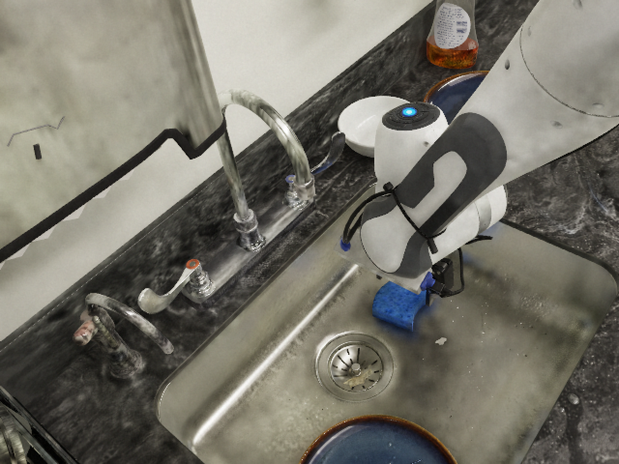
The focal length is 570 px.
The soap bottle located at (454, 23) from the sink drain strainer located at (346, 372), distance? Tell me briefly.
approx 669 mm
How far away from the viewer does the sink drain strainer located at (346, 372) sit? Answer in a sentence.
That's 887 mm.
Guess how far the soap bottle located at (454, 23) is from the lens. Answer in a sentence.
Its depth is about 1059 mm.
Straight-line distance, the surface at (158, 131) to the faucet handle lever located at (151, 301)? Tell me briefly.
~304 mm
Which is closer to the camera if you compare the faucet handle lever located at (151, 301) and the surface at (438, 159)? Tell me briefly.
Closer: the surface at (438, 159)
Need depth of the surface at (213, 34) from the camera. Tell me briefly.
722 mm, roughly.
